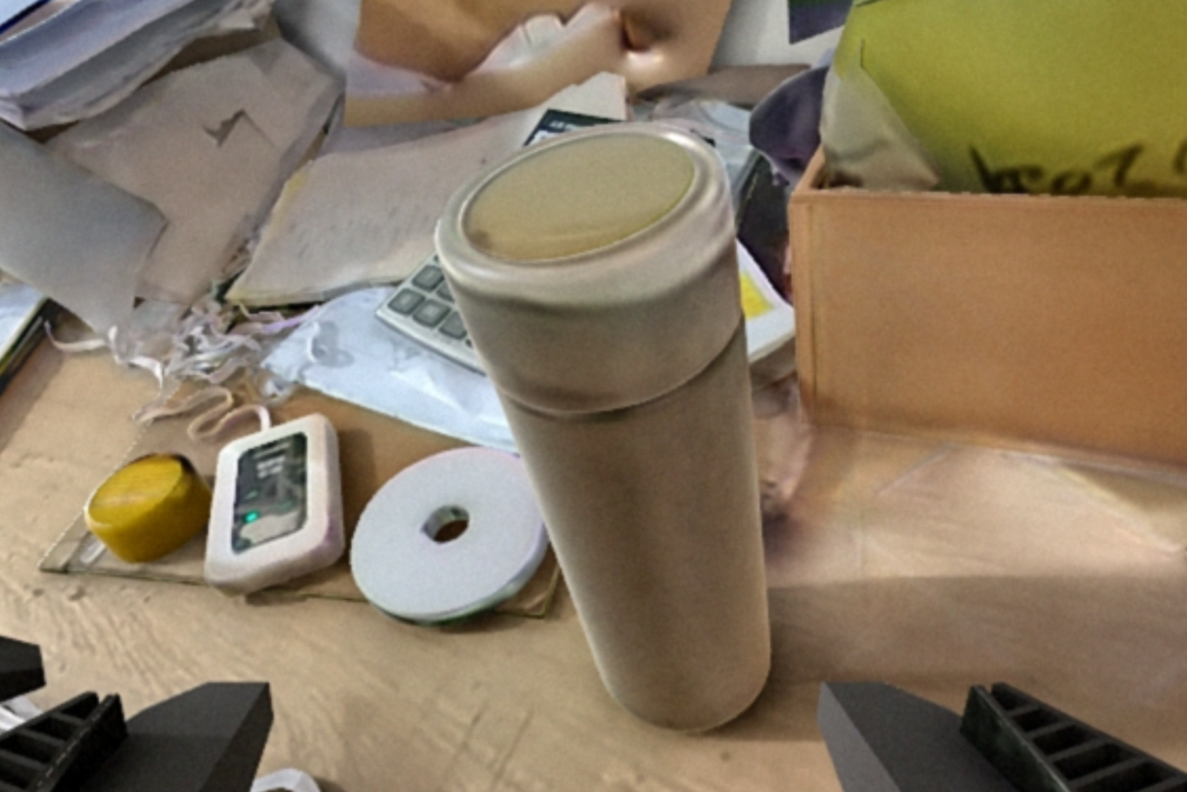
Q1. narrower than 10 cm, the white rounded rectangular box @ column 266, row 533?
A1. Yes

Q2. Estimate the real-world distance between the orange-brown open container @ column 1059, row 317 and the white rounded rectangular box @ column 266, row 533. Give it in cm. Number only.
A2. 32.7

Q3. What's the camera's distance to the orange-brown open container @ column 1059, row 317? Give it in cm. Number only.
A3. 27.1

